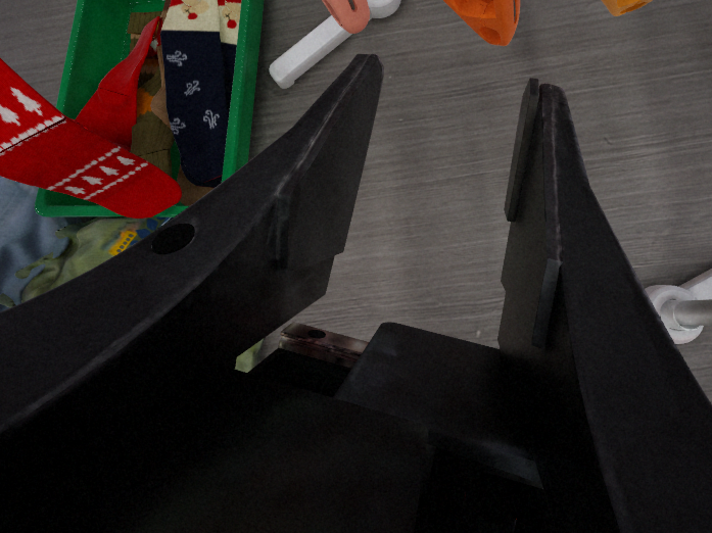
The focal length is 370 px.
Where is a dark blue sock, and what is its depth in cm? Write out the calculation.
Location: (191, 104)
Endpoints: (165, 89), (224, 84)
Size in pixels = sqrt((224 - 165)^2 + (89 - 84)^2) = 59 px
Physical size ≈ 7.2 cm
Distance = focal length * physical size / size in pixels = 370 * 7.2 / 59 = 45.2 cm
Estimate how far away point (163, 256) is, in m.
0.060
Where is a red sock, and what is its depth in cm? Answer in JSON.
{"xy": [15, 119], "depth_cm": 25.5}
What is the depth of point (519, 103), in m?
0.471
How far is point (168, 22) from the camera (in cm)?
49.3
